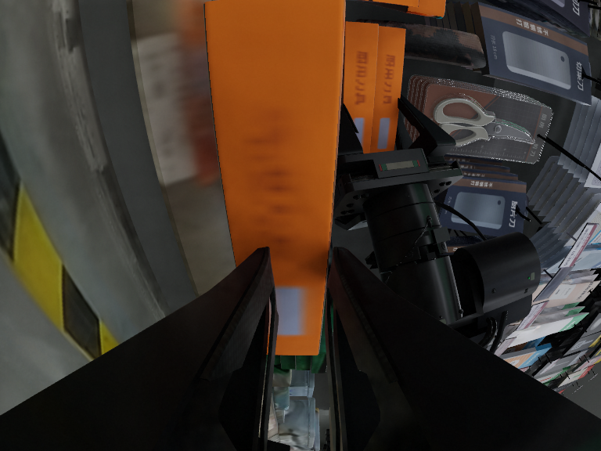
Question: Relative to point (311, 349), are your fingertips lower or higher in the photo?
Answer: Higher

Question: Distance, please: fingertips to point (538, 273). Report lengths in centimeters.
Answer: 21.5 centimeters

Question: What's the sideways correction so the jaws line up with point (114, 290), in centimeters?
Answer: Left: 17.4 centimeters

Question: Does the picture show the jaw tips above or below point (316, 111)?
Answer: Below

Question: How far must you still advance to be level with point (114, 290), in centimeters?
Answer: 11.0 centimeters

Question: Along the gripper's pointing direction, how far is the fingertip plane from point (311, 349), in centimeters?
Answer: 0.7 centimeters

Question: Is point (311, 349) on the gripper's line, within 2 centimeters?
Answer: No

